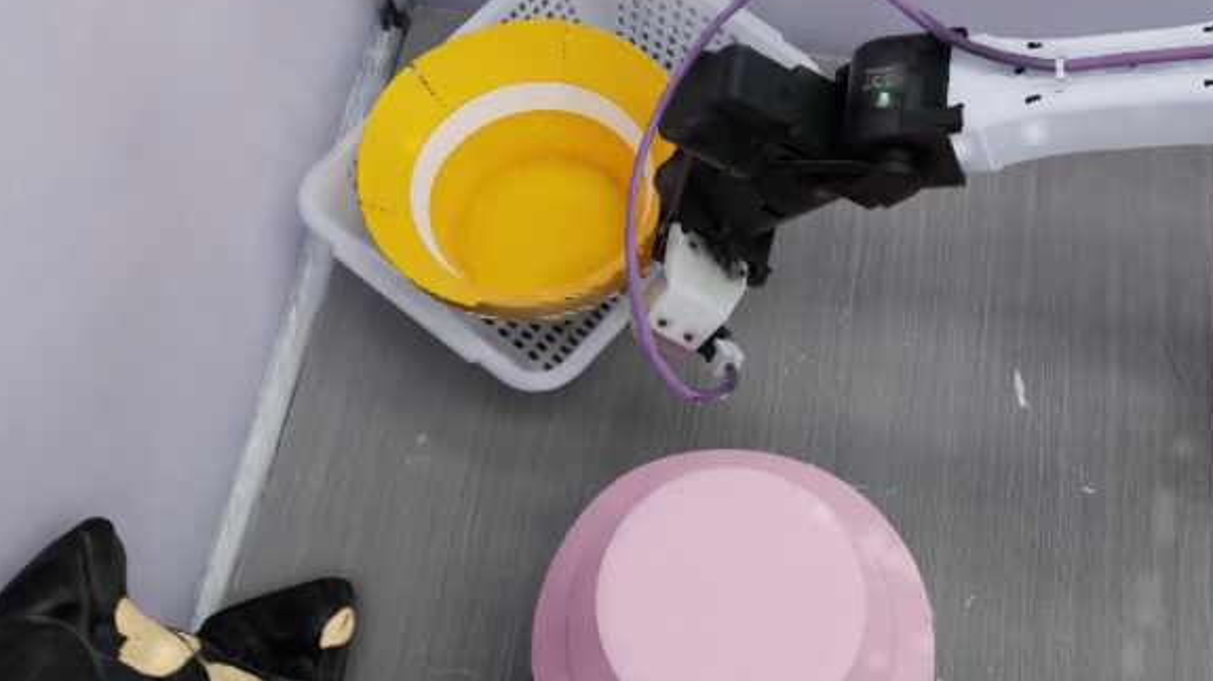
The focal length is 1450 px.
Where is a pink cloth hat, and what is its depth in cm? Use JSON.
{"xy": [756, 582], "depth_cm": 74.9}
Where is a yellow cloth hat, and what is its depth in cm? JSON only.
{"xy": [469, 178], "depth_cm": 115.1}
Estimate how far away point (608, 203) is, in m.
1.156
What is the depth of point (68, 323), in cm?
83.6
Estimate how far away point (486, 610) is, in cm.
103.6
